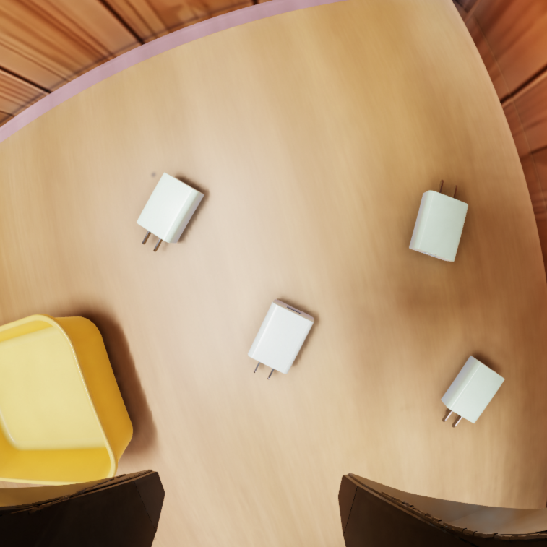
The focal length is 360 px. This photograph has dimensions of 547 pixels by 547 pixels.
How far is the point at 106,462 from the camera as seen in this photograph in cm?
29.0

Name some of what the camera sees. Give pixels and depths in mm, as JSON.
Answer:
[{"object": "yellow storage bin", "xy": [11, 426], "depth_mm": 341}, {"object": "white plug", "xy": [475, 386], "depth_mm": 261}]

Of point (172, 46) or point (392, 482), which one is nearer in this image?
point (392, 482)

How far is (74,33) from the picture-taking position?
26.2 cm

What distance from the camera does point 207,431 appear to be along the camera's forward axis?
31.3 cm

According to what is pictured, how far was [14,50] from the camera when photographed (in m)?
0.241

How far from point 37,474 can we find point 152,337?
207 mm

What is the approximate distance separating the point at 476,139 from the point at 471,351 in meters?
0.188

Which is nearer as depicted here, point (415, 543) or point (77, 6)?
point (415, 543)

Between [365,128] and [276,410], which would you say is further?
[276,410]

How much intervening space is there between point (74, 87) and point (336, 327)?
387 millimetres

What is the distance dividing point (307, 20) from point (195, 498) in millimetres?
483

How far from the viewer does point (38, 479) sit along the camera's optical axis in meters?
0.273

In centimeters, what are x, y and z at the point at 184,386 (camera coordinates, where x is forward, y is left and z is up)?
(31.2, 8.1, -10.3)

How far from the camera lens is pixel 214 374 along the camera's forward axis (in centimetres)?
30.8

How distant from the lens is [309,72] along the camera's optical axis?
0.283 meters

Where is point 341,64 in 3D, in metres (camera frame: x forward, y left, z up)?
(0.280, -0.059, 0.185)

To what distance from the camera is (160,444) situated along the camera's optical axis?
31.9 cm
